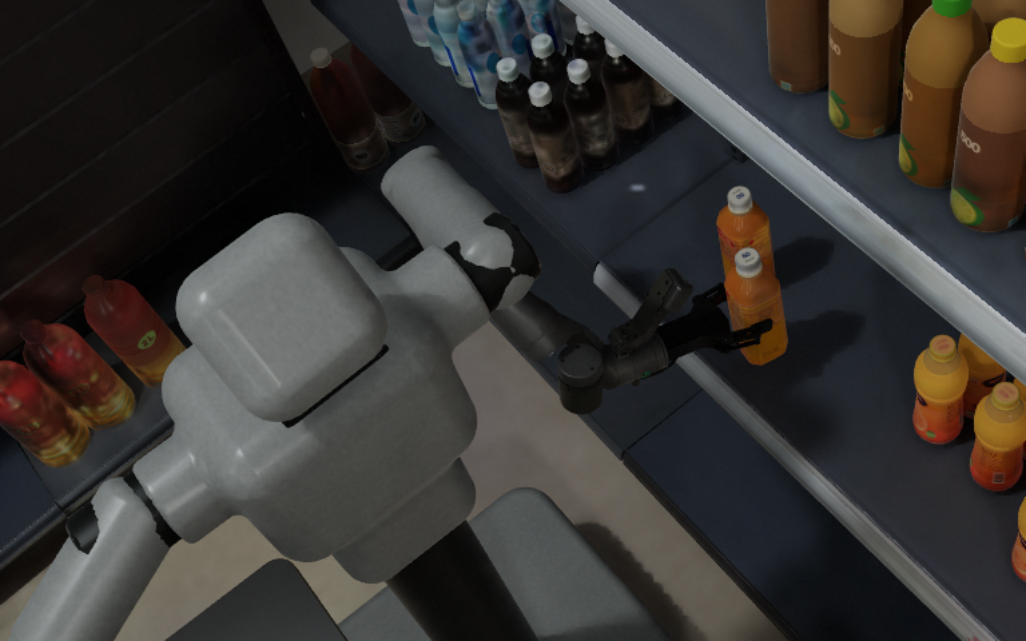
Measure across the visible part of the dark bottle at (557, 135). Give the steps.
Actual size ≈ 6.4 cm
Endpoints: (533, 142), (573, 131)
Size in the image = √((573 − 533)² + (142 − 131)²) = 41 px
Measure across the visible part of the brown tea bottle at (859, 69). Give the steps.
Actual size ≈ 5.9 cm
Endpoints: (829, 69), (899, 69)
Size in the image = 899 − 829 = 70 px
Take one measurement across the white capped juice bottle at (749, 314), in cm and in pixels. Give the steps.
Actual size ≈ 7.4 cm
Endpoints: (730, 318), (782, 309)
Size in the image = √((782 − 730)² + (318 − 309)²) = 53 px
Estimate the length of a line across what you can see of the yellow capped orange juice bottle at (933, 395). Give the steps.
Actual size ≈ 5.6 cm
Endpoints: (916, 395), (963, 396)
Size in the image = √((963 − 916)² + (396 − 395)²) = 47 px
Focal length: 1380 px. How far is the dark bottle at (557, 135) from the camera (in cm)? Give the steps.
Depth = focal length × actual size / size in the image = 1380 × 6.4 / 41 = 215.4 cm
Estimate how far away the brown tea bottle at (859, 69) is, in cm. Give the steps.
Depth = focal length × actual size / size in the image = 1380 × 5.9 / 70 = 116.3 cm
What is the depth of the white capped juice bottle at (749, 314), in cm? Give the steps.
Depth = focal length × actual size / size in the image = 1380 × 7.4 / 53 = 192.7 cm
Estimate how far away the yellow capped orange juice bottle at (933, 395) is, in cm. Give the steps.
Depth = focal length × actual size / size in the image = 1380 × 5.6 / 47 = 164.4 cm
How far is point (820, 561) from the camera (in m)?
2.38
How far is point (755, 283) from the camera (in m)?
1.78
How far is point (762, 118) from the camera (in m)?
1.31
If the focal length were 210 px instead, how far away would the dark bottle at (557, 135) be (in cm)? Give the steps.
Depth = focal length × actual size / size in the image = 210 × 6.4 / 41 = 32.8 cm
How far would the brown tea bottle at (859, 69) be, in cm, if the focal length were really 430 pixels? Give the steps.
Depth = focal length × actual size / size in the image = 430 × 5.9 / 70 = 36.2 cm
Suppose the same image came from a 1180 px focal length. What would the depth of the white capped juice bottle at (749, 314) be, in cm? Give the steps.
Depth = focal length × actual size / size in the image = 1180 × 7.4 / 53 = 164.8 cm
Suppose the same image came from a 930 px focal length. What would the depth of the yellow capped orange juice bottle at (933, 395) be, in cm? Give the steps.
Depth = focal length × actual size / size in the image = 930 × 5.6 / 47 = 110.8 cm
